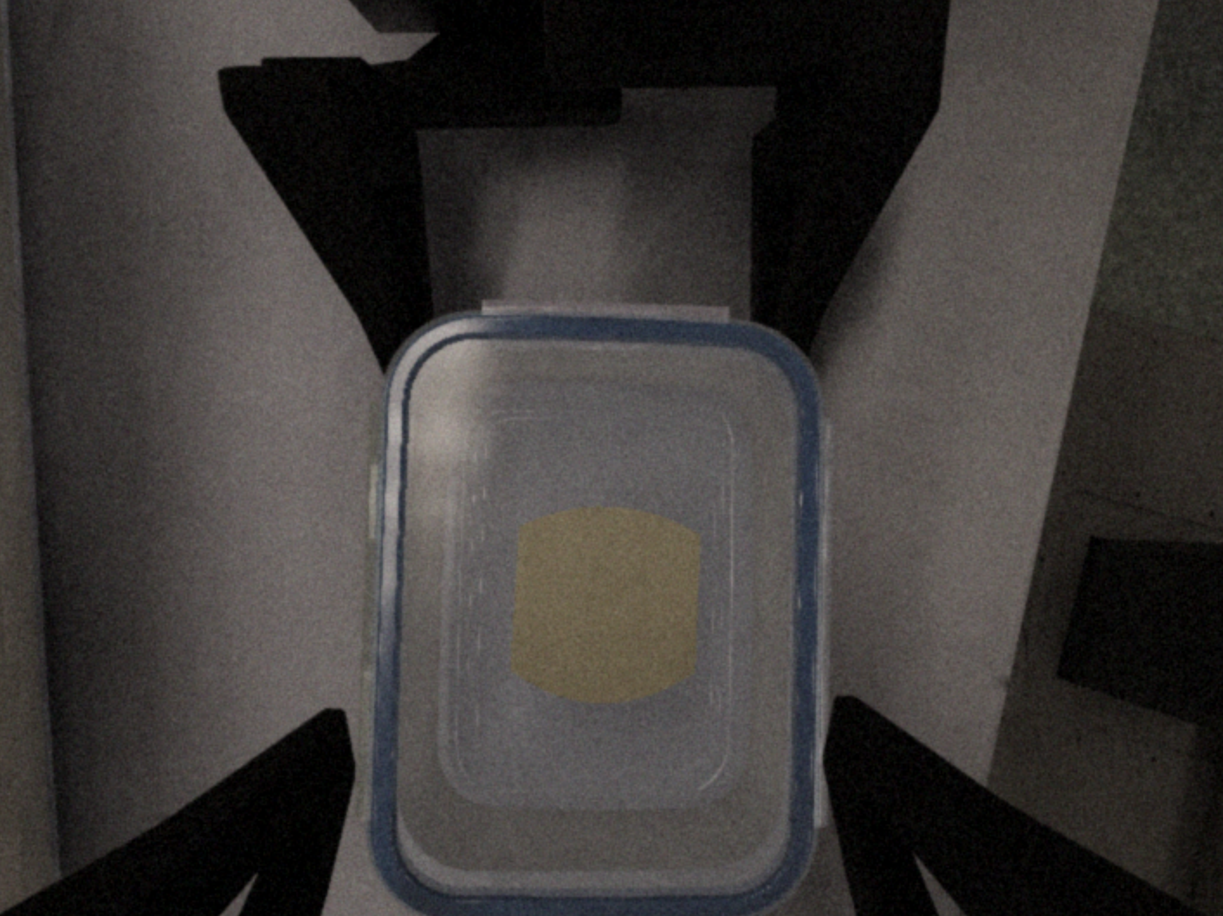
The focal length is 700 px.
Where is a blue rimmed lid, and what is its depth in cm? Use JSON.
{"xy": [520, 442], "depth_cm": 14.0}
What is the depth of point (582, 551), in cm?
13.9
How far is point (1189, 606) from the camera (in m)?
0.477
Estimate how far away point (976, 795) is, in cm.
7.7
